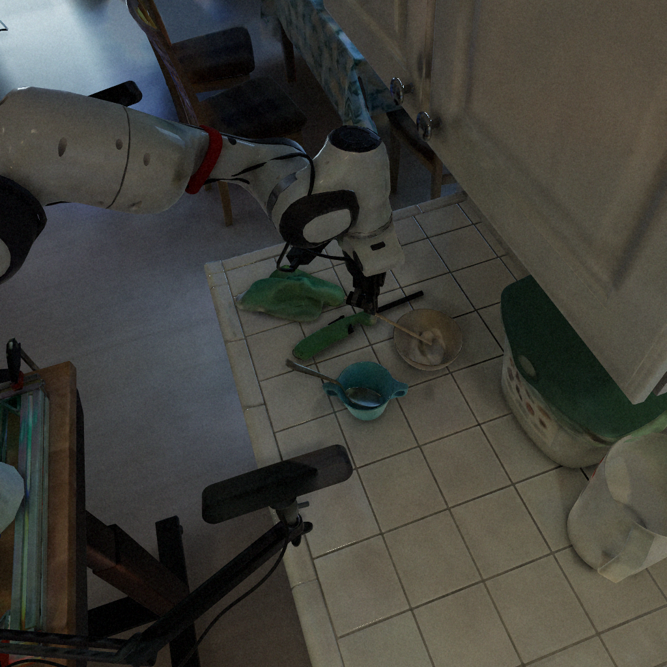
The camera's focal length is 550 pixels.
(1) In this picture, how far from the camera is the spot at pixel (x=331, y=656)?
Solution: around 75.1 centimeters
(2) Which of the spot at pixel (x=509, y=152) and the spot at pixel (x=274, y=398) is at the front, depth-wise?
Solution: the spot at pixel (x=509, y=152)
(3) How far from the spot at pixel (x=336, y=490) is the spot at pixel (x=274, y=398)?
Solution: around 20.8 centimeters
(4) Quick sanity check: the green cloth at (x=303, y=291) more than 200 centimeters out from the camera?
Solution: no
(5) How far is the spot at pixel (x=7, y=652) from where the picture was taken?
Solution: around 66.3 centimeters
(6) Say the depth of the green lighter at (x=342, y=325).
Solution: around 106.6 centimeters
(7) Of the spot at pixel (x=260, y=123) and the spot at pixel (x=336, y=490), which has the smaller depth?
Solution: the spot at pixel (x=336, y=490)
(8) What is the direct line distance between the green cloth at (x=303, y=291) and the spot at pixel (x=7, y=652)?
Solution: around 73.6 centimeters
